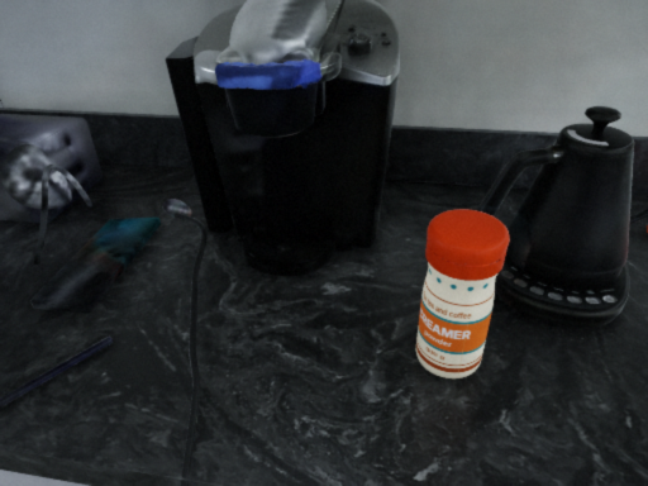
(1) Looking at this photo, what's the depth of the creamer bottle seen at (x=454, y=353)? Use meters. Format: JSON
Solution: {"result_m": 0.51}
(2) the spot at pixel (x=584, y=475) or the dark blue pen seen at (x=87, y=353) nearer to camera
Format: JSON
Solution: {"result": "spot at pixel (x=584, y=475)"}
(3) For this image, is the black electric kettle seen at (x=563, y=239) less than 1 m away from the camera? Format: JSON
Solution: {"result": true}
